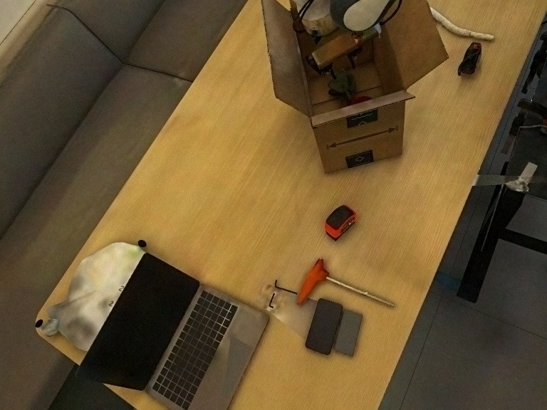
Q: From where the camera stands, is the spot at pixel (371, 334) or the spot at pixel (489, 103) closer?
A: the spot at pixel (371, 334)
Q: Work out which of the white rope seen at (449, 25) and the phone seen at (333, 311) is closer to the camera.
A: the phone
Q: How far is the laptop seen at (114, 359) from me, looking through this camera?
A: roughly 0.928 m
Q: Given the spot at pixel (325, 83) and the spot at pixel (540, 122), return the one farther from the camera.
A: the spot at pixel (325, 83)
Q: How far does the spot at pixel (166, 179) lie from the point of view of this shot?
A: roughly 1.263 m
